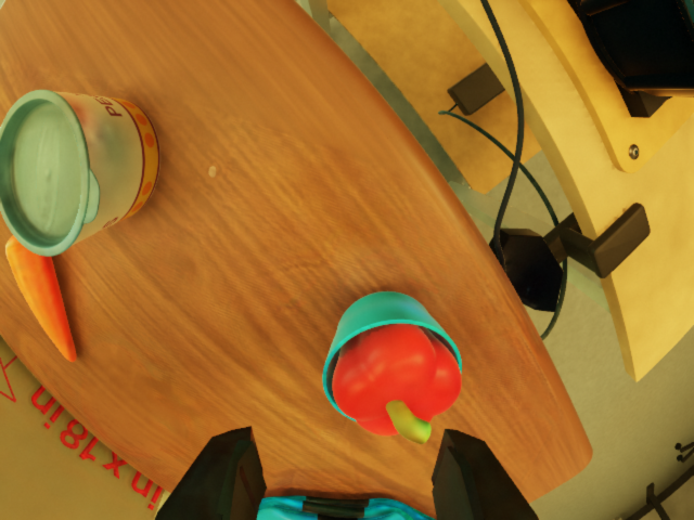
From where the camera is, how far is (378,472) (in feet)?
0.69

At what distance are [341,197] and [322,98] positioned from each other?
0.144 feet

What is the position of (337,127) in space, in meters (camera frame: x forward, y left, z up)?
(0.135, 0.004, 0.056)

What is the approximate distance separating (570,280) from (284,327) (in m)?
0.33

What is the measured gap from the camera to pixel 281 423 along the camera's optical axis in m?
0.19

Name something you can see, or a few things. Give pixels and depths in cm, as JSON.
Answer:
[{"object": "orange carrot", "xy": [33, 267], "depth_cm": 13.3}, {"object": "can", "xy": [111, 119], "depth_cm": 10.0}, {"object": "red bell pepper", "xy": [412, 378], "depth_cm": 10.8}]

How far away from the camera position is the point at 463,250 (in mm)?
153

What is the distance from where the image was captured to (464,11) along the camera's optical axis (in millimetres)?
123

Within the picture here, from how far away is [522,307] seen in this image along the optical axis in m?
0.17

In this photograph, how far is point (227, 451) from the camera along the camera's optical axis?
2.85 inches

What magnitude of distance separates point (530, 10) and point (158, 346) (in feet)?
0.88

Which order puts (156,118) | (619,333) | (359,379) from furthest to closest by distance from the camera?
(619,333) > (156,118) > (359,379)

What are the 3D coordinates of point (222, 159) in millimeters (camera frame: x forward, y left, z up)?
(139, 55, 44)

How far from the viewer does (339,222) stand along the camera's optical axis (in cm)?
14.9

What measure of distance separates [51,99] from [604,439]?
2.12 meters

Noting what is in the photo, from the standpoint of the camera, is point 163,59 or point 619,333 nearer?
point 163,59

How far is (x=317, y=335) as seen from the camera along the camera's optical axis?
0.17m

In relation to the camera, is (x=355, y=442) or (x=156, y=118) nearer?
(x=156, y=118)
